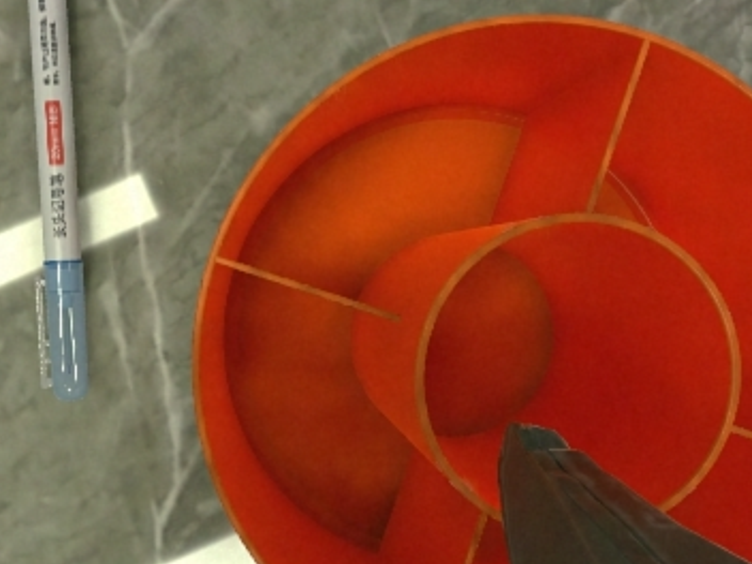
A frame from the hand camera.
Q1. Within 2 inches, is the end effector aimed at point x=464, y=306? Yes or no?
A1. No

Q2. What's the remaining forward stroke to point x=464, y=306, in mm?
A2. 101 millimeters

